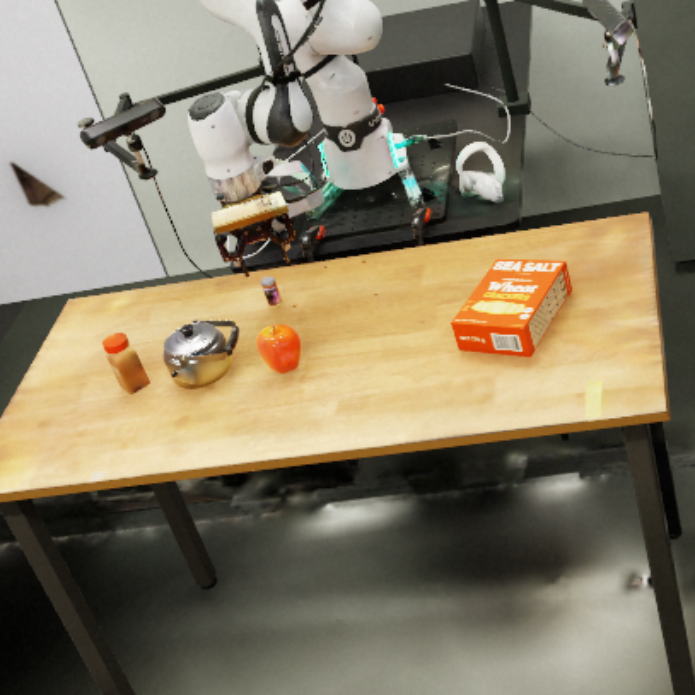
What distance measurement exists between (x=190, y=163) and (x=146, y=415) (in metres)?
1.933

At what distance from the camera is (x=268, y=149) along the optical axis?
4.036 m

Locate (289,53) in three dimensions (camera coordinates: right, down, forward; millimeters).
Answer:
(-100, -504, 2227)

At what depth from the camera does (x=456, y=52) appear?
9.942 ft

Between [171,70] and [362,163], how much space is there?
1.466m

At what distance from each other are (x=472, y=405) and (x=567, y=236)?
0.500 metres

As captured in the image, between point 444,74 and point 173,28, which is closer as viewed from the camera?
point 444,74

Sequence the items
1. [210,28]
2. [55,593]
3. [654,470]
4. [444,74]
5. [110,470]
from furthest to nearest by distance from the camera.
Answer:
[210,28] → [444,74] → [55,593] → [110,470] → [654,470]

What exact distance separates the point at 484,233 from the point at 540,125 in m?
1.450

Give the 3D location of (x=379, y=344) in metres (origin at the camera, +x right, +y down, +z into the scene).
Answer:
(0.057, -0.006, 2.286)

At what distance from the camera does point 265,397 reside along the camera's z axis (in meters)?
2.248

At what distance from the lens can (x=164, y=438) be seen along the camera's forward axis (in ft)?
7.317

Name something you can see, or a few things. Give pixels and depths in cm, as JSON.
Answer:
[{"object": "red cracker box", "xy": [506, 325], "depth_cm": 212.0}, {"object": "hand controller", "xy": [489, 186], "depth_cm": 257.1}, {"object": "kettle", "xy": [188, 367], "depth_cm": 229.0}, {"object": "red fruit", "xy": [282, 345], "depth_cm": 224.1}]

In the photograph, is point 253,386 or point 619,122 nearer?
point 253,386

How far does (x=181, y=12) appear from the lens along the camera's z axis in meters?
3.804

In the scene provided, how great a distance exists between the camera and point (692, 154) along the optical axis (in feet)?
10.995

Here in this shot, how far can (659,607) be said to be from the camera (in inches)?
88.03

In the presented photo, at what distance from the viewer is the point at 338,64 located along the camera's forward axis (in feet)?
8.470
